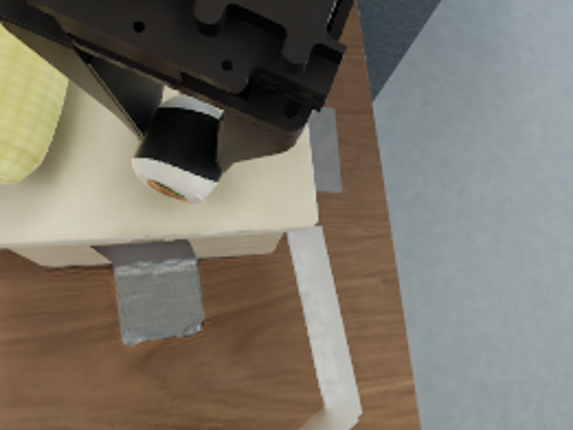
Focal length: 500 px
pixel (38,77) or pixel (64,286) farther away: pixel (64,286)
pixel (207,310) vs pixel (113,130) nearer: pixel (113,130)
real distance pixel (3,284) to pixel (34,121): 15 centimetres
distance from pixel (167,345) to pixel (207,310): 3 centimetres
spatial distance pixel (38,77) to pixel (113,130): 4 centimetres
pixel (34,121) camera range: 20 centimetres
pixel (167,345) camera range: 31 centimetres
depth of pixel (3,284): 30 centimetres
